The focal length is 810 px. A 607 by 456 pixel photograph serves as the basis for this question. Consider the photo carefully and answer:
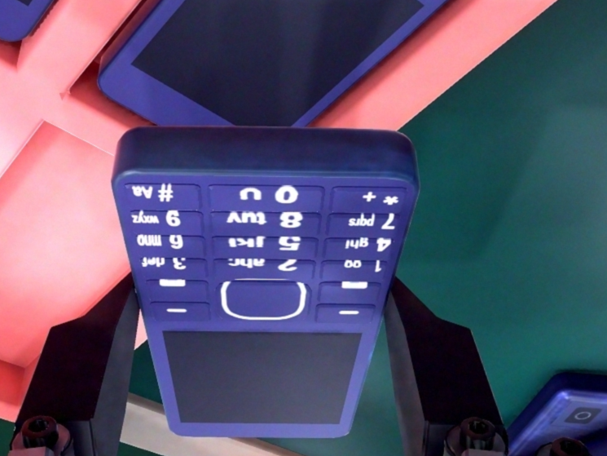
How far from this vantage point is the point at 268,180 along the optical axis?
14.0 centimetres

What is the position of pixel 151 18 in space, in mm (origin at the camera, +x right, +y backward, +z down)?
(-37, -197, -51)

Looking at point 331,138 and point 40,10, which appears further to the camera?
point 40,10

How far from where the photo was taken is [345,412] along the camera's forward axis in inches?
9.10

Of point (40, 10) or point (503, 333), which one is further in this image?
point (503, 333)

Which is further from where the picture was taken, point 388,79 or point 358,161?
point 388,79

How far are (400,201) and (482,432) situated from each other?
0.042 metres

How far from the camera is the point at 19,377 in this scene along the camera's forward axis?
1.066 feet

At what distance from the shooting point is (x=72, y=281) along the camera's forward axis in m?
0.291

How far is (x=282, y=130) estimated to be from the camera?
144mm

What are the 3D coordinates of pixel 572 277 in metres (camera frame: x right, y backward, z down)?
(0.110, -0.336, 0.020)

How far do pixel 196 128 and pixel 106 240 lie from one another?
14.3 cm

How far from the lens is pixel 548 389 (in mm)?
396

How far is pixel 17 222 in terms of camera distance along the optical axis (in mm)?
266

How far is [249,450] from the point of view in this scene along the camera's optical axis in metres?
0.431

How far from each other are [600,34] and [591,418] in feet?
0.739

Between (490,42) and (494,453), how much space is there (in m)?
0.121
